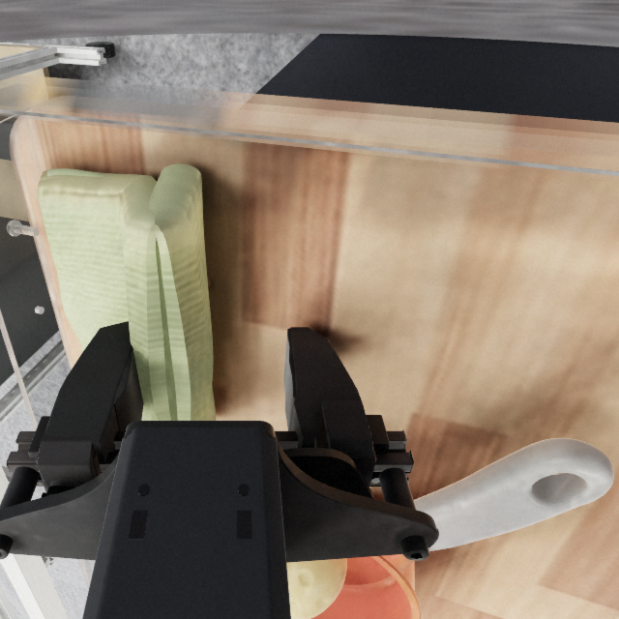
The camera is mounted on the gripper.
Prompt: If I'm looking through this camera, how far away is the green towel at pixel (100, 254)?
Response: Roughly 160 millimetres.

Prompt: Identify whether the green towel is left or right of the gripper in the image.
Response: It's left for the green towel.

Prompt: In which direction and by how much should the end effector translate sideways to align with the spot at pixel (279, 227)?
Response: Looks like 19 millimetres right.

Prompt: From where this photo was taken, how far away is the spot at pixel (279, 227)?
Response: Close to 148 millimetres.

